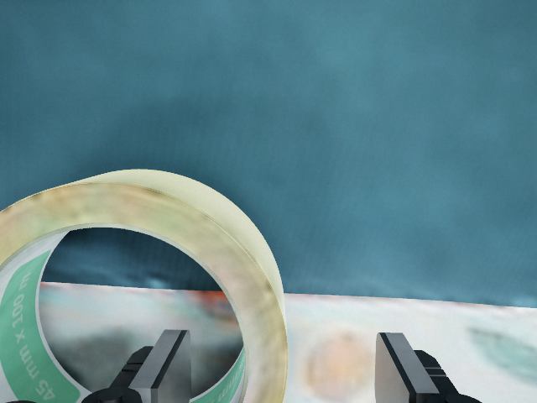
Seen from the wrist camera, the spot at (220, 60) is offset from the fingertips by 2.2 cm to the left.
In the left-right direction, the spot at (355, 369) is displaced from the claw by 2.6 cm to the right.
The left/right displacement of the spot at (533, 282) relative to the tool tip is 8.9 cm to the right.
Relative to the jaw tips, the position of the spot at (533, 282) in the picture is higher.
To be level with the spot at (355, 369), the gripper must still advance 4.0 cm.
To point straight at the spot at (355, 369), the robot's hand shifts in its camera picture down.
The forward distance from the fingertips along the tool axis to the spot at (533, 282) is 4.2 cm.
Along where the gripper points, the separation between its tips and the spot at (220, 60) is 3.9 cm.
